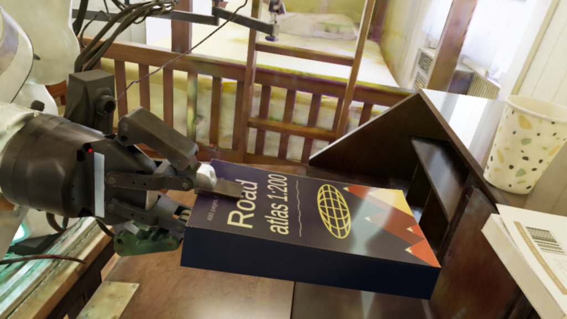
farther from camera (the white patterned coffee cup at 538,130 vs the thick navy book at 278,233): the white patterned coffee cup
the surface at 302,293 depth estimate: 0.616m
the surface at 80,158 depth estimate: 0.290m
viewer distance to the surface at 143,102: 1.545m
